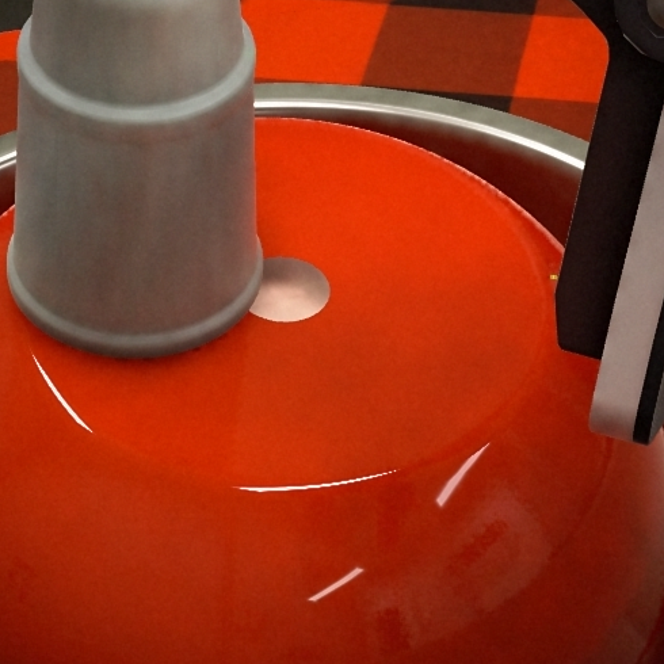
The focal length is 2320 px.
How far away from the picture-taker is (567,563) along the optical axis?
0.38 metres

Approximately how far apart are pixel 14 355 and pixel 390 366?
0.06m

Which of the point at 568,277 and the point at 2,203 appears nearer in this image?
the point at 568,277

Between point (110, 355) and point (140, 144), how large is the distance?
0.04m

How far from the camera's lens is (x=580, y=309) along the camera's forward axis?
0.23m

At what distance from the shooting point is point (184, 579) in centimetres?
36.1

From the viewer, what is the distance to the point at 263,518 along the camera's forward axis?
1.183 ft

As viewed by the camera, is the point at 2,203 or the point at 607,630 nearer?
the point at 607,630

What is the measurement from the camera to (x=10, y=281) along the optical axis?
15.20 inches

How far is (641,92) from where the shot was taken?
0.752 ft

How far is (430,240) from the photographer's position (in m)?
0.40

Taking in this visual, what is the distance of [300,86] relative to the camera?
0.48 metres

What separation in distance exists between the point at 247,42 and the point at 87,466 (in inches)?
2.80

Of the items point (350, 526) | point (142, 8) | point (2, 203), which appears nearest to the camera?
point (142, 8)

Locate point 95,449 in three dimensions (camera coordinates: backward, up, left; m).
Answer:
(-0.367, -0.018, 0.037)

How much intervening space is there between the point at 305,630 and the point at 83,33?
0.322ft

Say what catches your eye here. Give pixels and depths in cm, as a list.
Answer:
- light grey shaker [179,182]: 35.8 cm

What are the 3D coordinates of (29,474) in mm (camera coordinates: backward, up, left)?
(-371, -23, 48)
